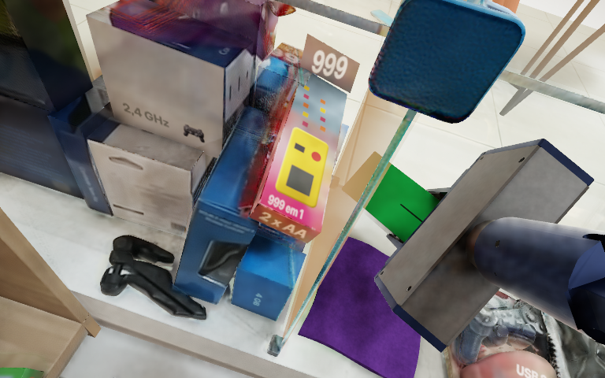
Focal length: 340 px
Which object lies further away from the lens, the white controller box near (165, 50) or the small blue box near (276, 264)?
the small blue box
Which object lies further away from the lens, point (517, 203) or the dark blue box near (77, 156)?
the dark blue box near (77, 156)
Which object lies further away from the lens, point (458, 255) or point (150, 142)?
point (150, 142)
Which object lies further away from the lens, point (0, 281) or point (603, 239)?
point (0, 281)
